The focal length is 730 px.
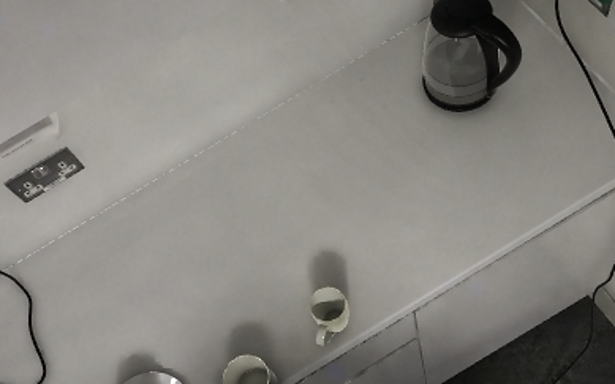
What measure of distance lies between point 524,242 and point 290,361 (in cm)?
52.8

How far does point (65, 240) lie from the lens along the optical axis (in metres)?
1.650

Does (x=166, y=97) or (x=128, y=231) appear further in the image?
(x=128, y=231)

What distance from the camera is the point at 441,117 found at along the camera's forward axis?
1.620 meters

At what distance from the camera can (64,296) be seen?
5.193 ft

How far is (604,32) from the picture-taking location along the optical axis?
149.6 centimetres

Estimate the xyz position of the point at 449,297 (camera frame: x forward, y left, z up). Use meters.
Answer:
(1.524, -0.296, -0.223)

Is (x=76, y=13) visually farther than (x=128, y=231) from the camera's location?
No

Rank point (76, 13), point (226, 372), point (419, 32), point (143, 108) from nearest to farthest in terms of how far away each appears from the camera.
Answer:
1. point (76, 13)
2. point (226, 372)
3. point (143, 108)
4. point (419, 32)

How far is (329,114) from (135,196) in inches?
19.00

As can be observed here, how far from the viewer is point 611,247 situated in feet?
6.076

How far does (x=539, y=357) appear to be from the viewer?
2.208 m

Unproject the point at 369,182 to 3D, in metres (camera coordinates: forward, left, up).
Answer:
(1.577, -0.131, 0.018)

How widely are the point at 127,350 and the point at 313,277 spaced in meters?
0.419

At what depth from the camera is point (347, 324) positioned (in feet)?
4.709

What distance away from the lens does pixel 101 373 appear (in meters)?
1.480

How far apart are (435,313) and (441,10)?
0.619m
